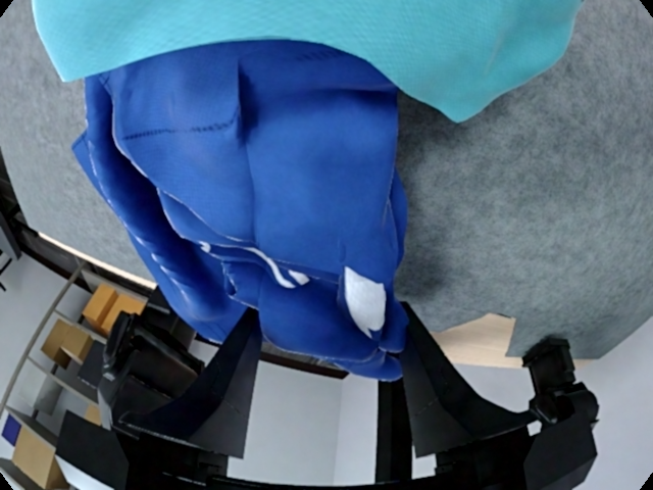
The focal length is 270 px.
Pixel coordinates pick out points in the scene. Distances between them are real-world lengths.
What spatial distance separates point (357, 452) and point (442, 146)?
1.838 m

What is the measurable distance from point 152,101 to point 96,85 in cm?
2.9

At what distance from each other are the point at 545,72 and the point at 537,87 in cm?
1.2

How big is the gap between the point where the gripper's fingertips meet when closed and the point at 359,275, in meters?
0.040

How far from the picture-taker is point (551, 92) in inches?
4.50

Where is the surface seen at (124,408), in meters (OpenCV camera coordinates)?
(-0.135, 0.110, 0.125)

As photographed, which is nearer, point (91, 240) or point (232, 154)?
point (232, 154)

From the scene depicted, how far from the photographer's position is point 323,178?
0.079 meters

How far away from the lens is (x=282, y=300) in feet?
0.346

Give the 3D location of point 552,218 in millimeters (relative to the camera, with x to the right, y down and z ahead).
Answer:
(191, -22, 176)

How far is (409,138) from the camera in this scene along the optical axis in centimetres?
15.5

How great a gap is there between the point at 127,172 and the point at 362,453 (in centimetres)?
180.6

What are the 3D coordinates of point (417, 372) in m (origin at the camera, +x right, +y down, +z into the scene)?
(0.036, 0.050, 0.096)

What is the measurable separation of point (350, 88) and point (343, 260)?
5.5 cm

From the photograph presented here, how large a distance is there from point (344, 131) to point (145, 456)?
0.129 meters

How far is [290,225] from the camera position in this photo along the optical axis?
0.083 metres

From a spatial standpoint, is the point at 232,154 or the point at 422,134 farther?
the point at 422,134

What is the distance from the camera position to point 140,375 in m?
0.145

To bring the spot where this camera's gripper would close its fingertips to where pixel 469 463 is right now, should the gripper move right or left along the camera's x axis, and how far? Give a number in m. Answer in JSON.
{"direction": "right", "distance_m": 0.044}

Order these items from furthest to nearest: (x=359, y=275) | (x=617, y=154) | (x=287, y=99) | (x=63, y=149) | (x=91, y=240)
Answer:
(x=91, y=240) > (x=63, y=149) > (x=617, y=154) > (x=359, y=275) > (x=287, y=99)

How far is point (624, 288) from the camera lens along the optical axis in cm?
21.9

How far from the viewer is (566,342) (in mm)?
284

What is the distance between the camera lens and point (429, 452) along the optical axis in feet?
0.265

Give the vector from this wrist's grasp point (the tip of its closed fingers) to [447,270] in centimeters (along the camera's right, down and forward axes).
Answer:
(10.7, -0.8, 10.0)

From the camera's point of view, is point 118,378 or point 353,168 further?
point 118,378

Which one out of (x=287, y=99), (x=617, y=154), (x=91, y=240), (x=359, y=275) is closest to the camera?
(x=287, y=99)

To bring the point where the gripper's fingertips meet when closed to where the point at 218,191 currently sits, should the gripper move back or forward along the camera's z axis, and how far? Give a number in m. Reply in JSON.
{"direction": "back", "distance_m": 0.039}
